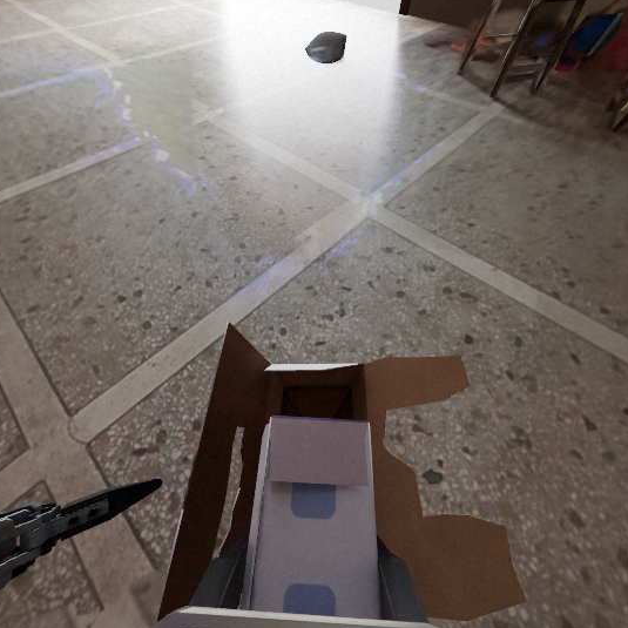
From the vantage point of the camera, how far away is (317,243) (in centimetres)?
74.7

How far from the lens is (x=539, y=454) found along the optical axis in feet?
1.38

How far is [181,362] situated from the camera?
1.795 feet

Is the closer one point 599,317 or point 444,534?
point 444,534

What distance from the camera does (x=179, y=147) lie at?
3.509 ft

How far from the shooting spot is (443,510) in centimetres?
37.9

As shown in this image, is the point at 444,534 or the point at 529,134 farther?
the point at 529,134

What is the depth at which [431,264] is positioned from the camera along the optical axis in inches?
27.19

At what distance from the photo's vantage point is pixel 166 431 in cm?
46.6

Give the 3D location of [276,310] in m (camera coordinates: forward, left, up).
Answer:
(0.618, 0.098, 0.001)

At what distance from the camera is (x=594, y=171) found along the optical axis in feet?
3.04

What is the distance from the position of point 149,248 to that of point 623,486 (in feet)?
4.21

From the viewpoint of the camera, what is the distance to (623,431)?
437 mm

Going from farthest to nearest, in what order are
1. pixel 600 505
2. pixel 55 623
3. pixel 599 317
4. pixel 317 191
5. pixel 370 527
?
pixel 317 191, pixel 599 317, pixel 600 505, pixel 55 623, pixel 370 527

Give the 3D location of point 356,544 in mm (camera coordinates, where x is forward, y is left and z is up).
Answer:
(97, -20, -110)

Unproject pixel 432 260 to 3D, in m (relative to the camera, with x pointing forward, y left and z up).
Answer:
(0.701, -0.367, 0.155)

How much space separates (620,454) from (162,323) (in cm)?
106.5

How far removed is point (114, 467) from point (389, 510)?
20.52 inches

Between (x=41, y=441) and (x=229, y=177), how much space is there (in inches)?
37.38

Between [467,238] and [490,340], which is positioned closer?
[490,340]

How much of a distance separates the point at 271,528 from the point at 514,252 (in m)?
0.94

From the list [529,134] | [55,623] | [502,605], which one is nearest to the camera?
[502,605]

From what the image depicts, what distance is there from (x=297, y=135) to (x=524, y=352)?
3.980 ft
